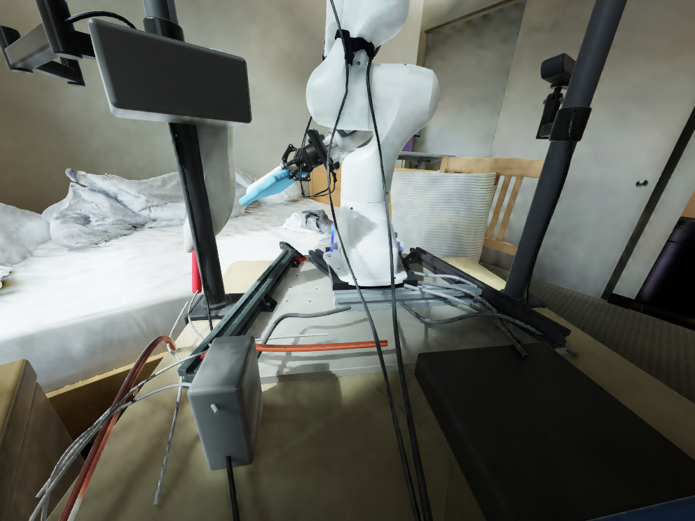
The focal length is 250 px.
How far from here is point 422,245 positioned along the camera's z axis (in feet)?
3.11

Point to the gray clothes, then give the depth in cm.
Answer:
(306, 220), 139.9 cm

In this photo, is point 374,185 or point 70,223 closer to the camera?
point 374,185

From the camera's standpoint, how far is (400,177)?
0.94m

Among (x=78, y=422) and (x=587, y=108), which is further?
(x=78, y=422)

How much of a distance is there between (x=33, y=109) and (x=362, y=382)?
88.87 inches

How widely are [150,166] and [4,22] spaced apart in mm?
785

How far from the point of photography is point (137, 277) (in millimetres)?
832

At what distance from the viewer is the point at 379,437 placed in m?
0.28

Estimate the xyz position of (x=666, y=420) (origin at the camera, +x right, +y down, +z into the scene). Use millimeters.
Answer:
(396, 199, 302)

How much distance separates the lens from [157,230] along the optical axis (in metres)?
1.33

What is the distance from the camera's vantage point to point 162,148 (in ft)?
5.94

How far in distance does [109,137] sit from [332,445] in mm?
2228

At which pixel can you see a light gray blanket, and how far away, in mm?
[94,225], 1132 mm

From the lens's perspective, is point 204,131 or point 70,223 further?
point 70,223

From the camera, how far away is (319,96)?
1.547 feet

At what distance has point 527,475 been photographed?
208 millimetres

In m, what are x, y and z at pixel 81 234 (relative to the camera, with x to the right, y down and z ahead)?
(-1.063, -0.103, 1.043)

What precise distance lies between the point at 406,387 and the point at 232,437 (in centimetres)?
16.4

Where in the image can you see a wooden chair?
(518, 167)
